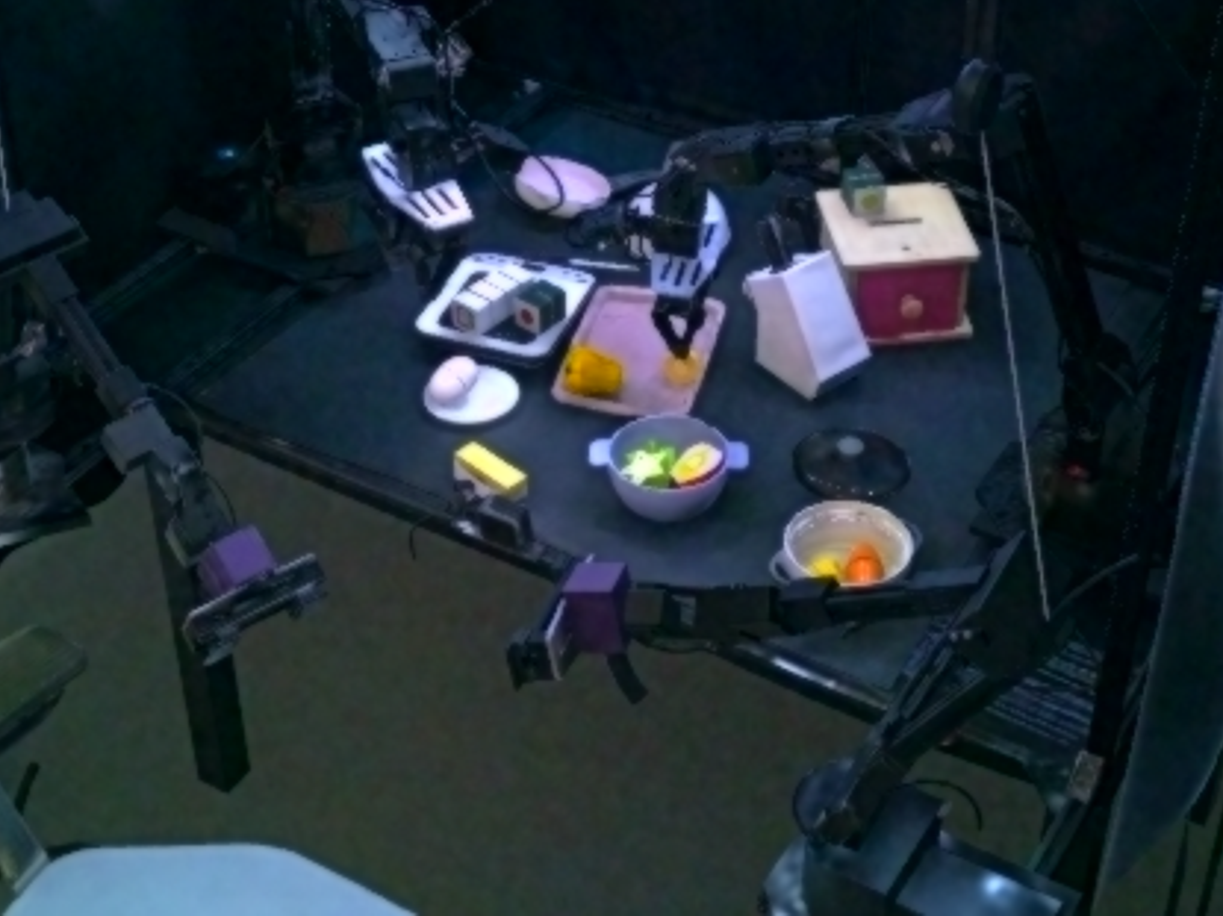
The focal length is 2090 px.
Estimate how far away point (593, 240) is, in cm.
212.2
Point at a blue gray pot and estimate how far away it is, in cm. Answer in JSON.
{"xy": [664, 431], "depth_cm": 210.5}
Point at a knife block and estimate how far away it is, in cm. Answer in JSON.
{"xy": [806, 337], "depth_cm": 216.3}
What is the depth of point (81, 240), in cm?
181.5
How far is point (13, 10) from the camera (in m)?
2.082
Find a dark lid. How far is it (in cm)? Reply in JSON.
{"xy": [853, 463], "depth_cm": 209.7}
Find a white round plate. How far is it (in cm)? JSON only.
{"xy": [499, 396], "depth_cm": 220.3}
